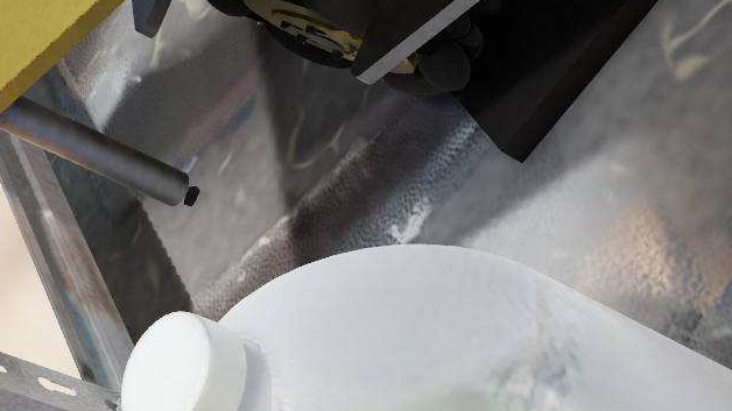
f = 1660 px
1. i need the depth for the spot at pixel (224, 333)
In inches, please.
Roughly 22.0 inches
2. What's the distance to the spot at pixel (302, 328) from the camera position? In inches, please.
Roughly 22.5 inches
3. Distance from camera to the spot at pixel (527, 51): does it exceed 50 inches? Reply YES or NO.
NO
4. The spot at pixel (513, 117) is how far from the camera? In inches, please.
Roughly 36.4 inches
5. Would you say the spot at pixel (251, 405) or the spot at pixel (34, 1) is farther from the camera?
The spot at pixel (34, 1)
